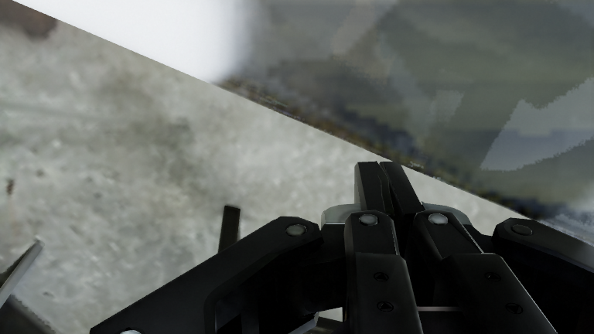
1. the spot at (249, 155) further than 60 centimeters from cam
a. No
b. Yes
b
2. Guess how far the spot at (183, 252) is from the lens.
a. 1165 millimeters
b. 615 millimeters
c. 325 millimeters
a
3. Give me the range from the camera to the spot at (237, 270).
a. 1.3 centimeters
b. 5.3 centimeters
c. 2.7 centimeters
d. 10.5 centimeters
d
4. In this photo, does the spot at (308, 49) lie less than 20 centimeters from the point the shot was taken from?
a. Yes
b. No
a
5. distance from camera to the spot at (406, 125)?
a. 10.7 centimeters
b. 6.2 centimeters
a
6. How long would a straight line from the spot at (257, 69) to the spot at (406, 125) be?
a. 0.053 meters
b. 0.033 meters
b
